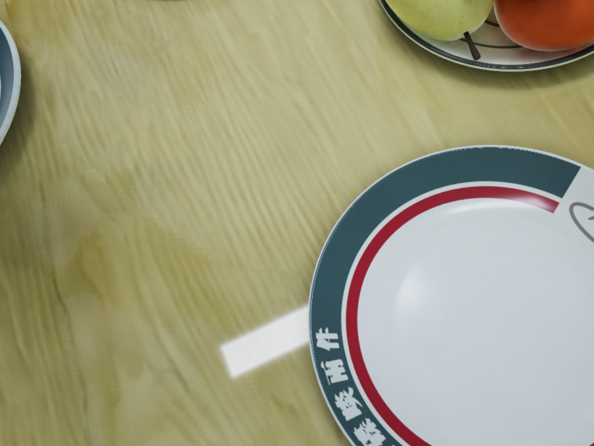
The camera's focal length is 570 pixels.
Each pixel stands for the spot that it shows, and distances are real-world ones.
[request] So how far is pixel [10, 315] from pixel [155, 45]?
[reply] About 21.0 cm
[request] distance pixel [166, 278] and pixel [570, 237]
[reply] About 23.5 cm
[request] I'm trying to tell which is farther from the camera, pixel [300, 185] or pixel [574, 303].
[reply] Pixel [300, 185]
